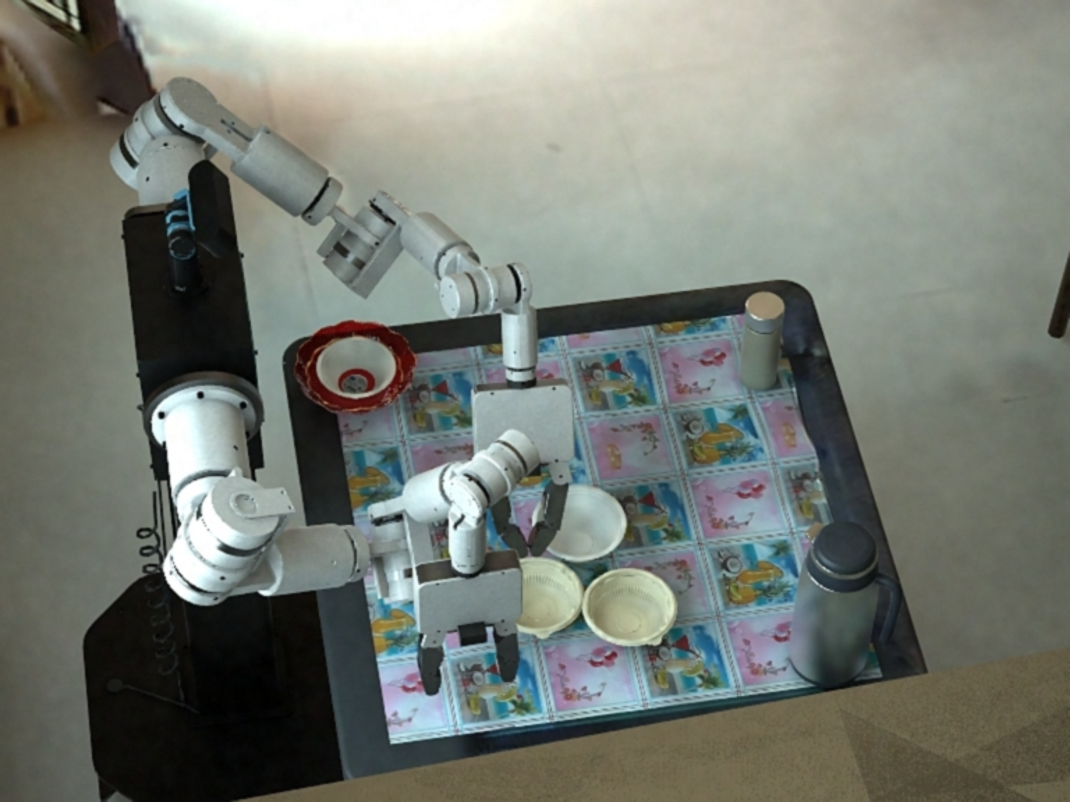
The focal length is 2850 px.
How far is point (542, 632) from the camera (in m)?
4.470
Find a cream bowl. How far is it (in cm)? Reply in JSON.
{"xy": [612, 603], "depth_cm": 455.5}
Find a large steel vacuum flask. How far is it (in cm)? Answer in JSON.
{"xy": [829, 653], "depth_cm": 438.5}
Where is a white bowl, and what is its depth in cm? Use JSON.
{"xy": [347, 359], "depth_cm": 485.3}
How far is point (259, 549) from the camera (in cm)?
394.1
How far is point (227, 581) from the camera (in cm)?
395.8
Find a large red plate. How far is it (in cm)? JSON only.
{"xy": [315, 341], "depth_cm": 485.2}
